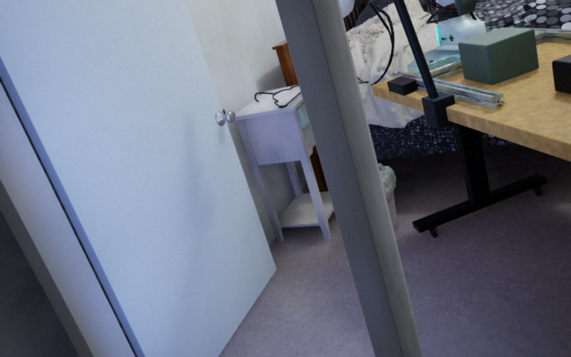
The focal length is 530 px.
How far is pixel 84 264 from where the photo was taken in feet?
4.888

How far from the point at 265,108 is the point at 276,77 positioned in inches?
22.53

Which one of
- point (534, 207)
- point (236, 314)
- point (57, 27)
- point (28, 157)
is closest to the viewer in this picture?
point (28, 157)

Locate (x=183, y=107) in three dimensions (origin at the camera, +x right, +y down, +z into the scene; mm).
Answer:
(-371, -258, 1920)

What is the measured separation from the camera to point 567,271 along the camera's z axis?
1877mm

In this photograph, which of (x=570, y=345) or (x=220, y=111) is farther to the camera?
(x=220, y=111)

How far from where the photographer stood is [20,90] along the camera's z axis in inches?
52.65

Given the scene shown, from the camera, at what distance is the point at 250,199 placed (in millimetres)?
2279

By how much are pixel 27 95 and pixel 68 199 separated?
0.292 metres

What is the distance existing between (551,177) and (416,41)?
1359 mm

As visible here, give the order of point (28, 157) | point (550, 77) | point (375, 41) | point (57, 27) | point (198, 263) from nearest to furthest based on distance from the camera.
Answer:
point (28, 157)
point (57, 27)
point (550, 77)
point (198, 263)
point (375, 41)

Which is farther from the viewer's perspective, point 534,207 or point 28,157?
point 534,207

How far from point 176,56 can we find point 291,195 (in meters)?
1.252

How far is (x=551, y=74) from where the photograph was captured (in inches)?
62.42

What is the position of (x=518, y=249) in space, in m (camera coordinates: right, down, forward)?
(0.913, 0.278, 2.071)

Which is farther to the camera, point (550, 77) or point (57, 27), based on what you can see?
point (550, 77)

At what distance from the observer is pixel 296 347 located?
75.38 inches

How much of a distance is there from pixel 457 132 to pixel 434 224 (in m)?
0.403

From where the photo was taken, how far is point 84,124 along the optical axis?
1509 mm

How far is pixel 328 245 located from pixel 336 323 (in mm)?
586

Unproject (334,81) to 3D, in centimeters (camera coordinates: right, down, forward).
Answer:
(7.8, -15.6, 84.9)

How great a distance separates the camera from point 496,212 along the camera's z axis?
236.3 centimetres

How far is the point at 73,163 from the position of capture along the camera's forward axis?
1.462m
